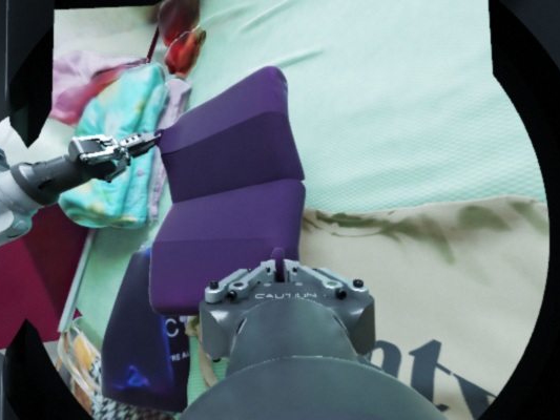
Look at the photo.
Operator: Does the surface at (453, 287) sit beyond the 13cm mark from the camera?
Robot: Yes
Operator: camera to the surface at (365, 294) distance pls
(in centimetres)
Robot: Approx. 11.6cm
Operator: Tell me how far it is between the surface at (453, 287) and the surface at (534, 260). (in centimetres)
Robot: Approx. 6.6cm
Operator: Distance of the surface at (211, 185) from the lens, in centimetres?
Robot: Approx. 33.7cm
